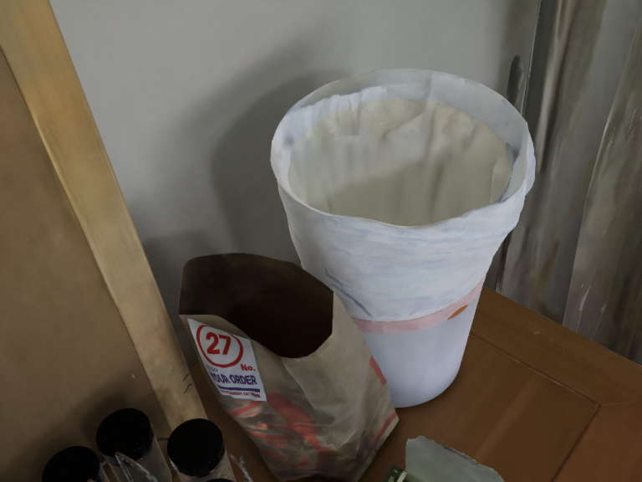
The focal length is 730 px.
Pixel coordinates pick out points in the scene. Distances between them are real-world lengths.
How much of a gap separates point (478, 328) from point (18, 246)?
59.8 cm

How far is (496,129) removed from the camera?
72.1 cm

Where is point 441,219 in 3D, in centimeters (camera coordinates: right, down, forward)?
(14.0, -2.5, 84.7)

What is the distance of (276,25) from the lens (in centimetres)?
81.5

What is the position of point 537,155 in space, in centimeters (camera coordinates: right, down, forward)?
(39.8, -15.8, 134.6)

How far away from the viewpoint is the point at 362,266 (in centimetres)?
65.3

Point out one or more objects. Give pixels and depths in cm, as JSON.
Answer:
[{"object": "paper bag", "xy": [276, 357], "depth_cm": 59.7}, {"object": "wire spice rack", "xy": [126, 472], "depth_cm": 57.6}, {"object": "white bucket", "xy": [416, 158], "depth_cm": 81.7}]

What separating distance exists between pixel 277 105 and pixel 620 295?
2.869ft

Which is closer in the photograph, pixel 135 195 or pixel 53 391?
pixel 53 391

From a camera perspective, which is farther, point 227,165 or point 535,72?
point 535,72

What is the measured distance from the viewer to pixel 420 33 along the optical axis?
1.066 meters

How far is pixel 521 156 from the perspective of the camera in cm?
66.5

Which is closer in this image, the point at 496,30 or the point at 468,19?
the point at 468,19

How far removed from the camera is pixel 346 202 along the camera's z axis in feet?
2.773

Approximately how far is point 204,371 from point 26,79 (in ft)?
1.044

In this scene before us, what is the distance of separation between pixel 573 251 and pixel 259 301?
89.4 centimetres

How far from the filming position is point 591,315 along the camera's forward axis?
4.820ft

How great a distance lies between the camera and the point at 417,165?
0.824m
